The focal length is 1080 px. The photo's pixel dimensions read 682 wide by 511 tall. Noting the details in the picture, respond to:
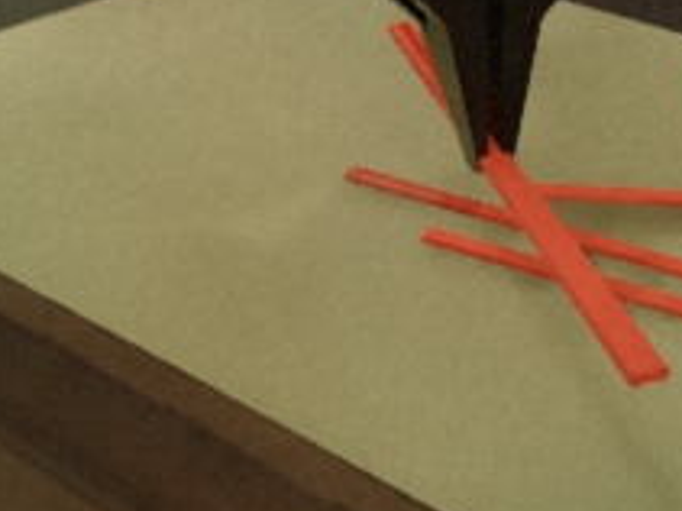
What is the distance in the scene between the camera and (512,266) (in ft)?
0.92

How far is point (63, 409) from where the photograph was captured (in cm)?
22.4

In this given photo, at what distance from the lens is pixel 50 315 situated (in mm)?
235

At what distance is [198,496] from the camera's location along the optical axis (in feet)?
0.67

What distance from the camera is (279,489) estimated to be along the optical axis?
0.20m

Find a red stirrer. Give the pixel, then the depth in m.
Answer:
(625, 341), 0.158 m
